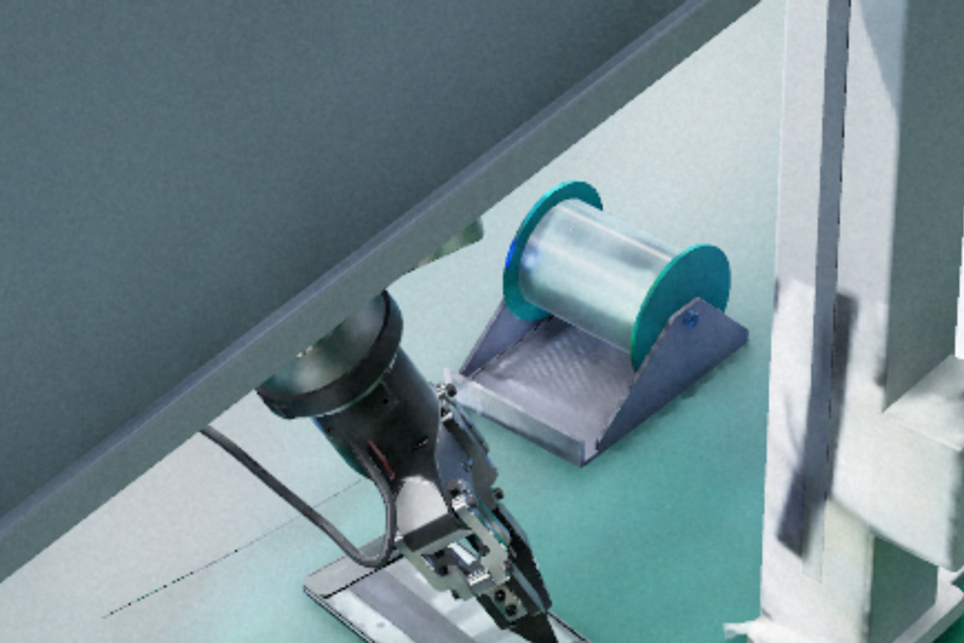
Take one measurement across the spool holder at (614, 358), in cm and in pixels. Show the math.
Physical size ~ 11.4 cm
Edge pixels: (545, 449), (658, 237)
Size in pixels = sqrt((658 - 545)**2 + (449 - 237)**2) = 240 px
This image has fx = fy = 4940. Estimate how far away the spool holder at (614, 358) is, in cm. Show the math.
Depth = focal length * physical size / size in pixels = 4940 * 11.4 / 240 = 234.7 cm
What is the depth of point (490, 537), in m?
2.104
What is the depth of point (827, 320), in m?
2.092
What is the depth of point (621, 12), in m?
1.849
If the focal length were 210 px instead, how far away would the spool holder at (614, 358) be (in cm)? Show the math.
Depth = focal length * physical size / size in pixels = 210 * 11.4 / 240 = 10.0 cm
